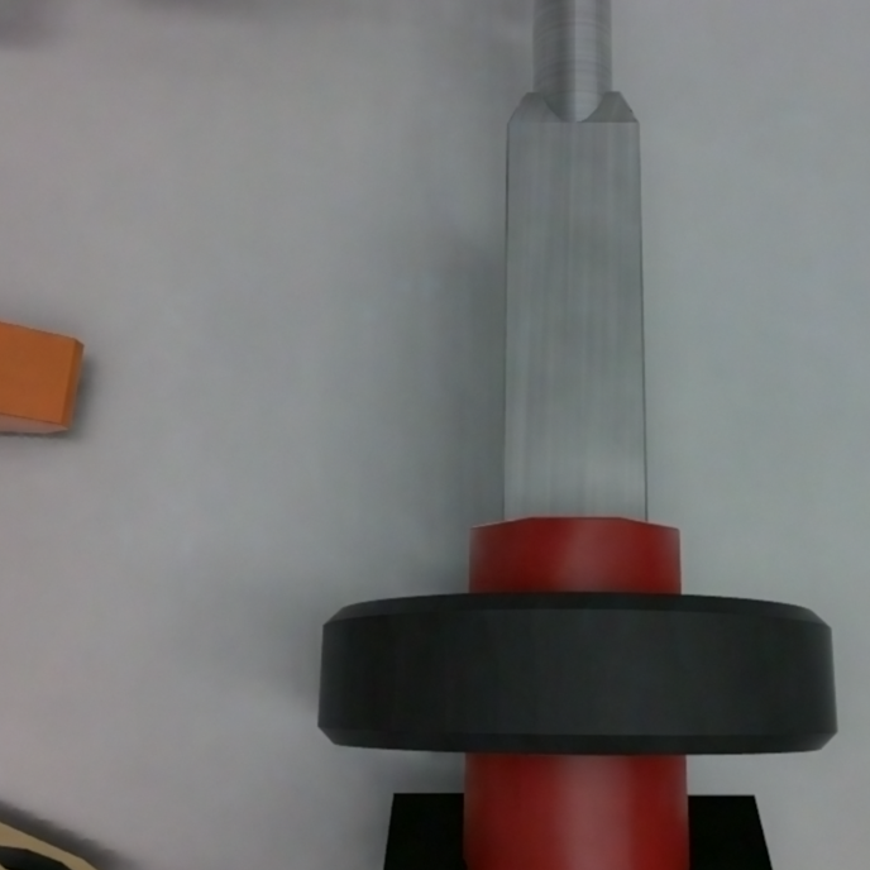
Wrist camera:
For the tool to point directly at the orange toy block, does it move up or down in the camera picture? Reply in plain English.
Seen from the hand camera, aiming at the orange toy block calls for a shift up.
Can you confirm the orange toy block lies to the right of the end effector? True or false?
False.
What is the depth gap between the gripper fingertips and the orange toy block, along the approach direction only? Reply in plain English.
In the gripper's forward direction, the gap from the tips to the orange toy block measures 5.1cm.
